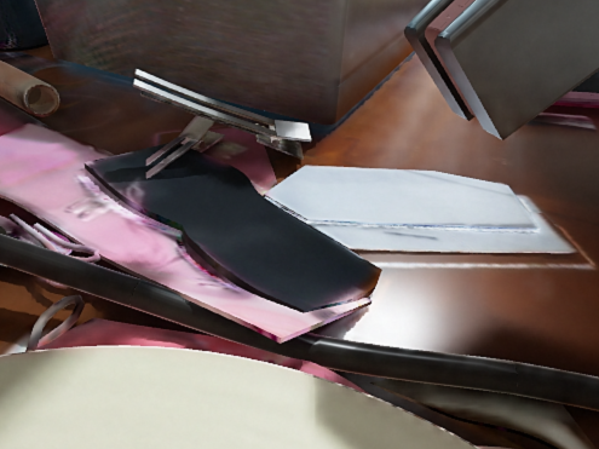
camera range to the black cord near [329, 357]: 0.07 m
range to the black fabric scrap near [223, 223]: 0.10 m
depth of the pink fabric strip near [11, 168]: 0.11 m
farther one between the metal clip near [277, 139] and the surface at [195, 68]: the surface at [195, 68]
